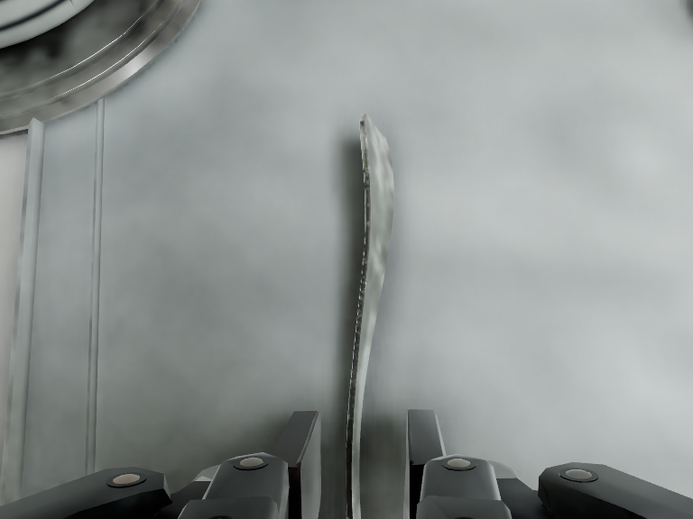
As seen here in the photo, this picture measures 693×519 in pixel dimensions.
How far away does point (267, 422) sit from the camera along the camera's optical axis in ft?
0.555

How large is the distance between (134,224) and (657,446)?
6.05 inches

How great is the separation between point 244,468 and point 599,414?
0.329 ft

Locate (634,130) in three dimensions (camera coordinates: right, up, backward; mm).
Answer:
(88, 40, -194)

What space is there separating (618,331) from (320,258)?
8.4cm

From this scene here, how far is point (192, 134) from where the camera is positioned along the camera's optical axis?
7.98 inches

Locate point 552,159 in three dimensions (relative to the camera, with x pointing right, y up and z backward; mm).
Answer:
(62, 30, -192)

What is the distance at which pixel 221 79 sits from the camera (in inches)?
8.26

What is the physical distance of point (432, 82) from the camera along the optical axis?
0.672 ft

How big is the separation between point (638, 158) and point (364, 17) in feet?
0.323

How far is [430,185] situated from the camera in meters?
0.191

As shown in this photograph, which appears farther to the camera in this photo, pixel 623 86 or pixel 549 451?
pixel 623 86

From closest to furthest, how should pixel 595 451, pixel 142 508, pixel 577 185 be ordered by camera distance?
pixel 142 508
pixel 595 451
pixel 577 185

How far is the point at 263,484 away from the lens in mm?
99

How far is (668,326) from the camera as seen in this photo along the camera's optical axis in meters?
0.171

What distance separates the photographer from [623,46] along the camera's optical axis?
8.11 inches

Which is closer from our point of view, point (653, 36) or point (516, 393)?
point (516, 393)
